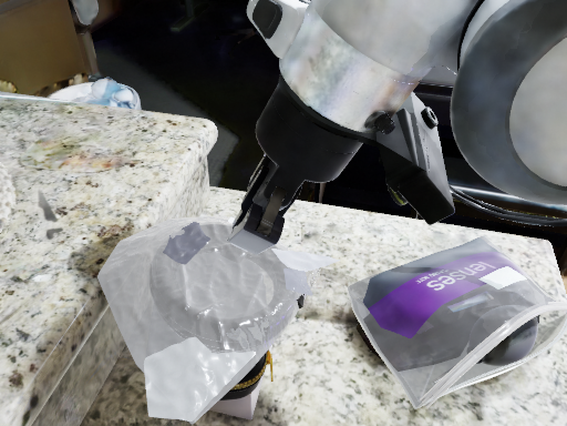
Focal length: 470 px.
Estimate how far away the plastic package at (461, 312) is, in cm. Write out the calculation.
Physical size ≈ 18.6 cm
Edge pixels: (373, 353), (534, 280)
Size in the image = sqrt((534 - 373)^2 + (353 - 280)^2) = 177 px
Depth = focal length * physical size / size in the image = 470 * 18.6 / 177 = 49.4 cm
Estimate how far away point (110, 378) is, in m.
0.467
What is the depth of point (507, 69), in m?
0.184
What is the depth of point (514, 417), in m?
0.446
